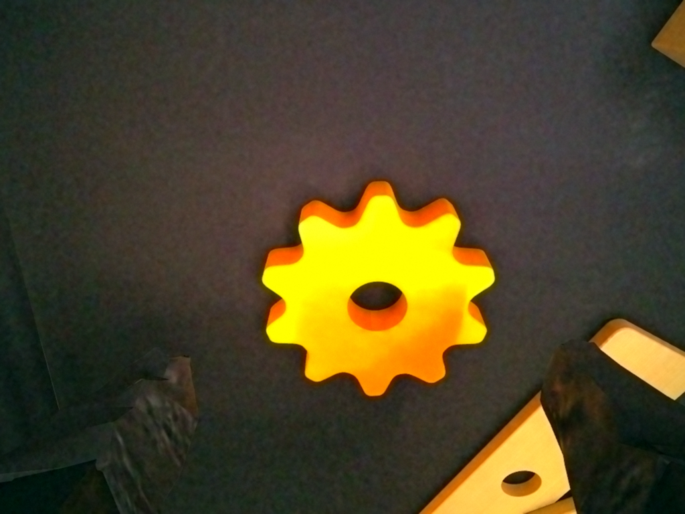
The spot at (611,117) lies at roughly 10.4 centimetres from the camera.
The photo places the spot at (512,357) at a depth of 13.4 centimetres.
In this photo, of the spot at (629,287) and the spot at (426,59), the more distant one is the spot at (629,287).
